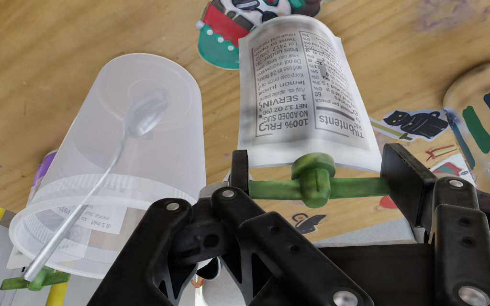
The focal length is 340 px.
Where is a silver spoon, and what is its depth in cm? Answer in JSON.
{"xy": [34, 270], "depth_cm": 20.9}
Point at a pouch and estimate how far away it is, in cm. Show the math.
Position in the image: (285, 57)
Edge pixels: (240, 92), (359, 93)
Size in the image = √((359 - 240)² + (93 - 92)²) = 119 px
True size ≈ 7.0 cm
Distance from the camera = focal length × true size / size in the image = 340 × 7.0 / 119 = 20.0 cm
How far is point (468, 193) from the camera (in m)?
0.110
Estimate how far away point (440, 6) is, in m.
0.238
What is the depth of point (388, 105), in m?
0.312
